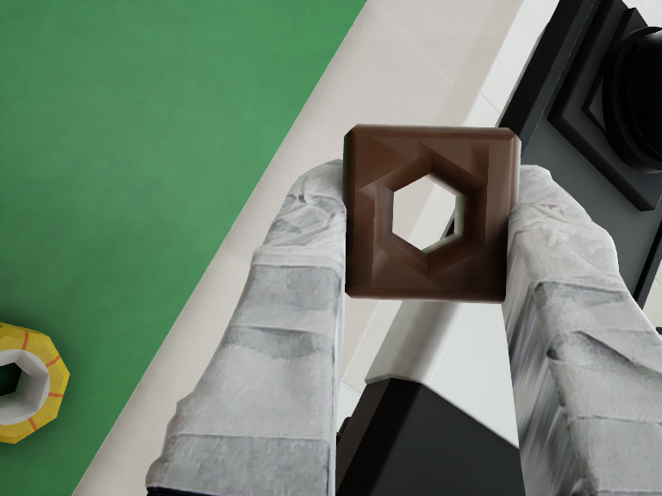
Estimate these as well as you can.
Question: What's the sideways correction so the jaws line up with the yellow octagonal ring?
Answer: left 9.0 centimetres

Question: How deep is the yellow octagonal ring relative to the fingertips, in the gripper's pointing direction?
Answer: 1.5 centimetres

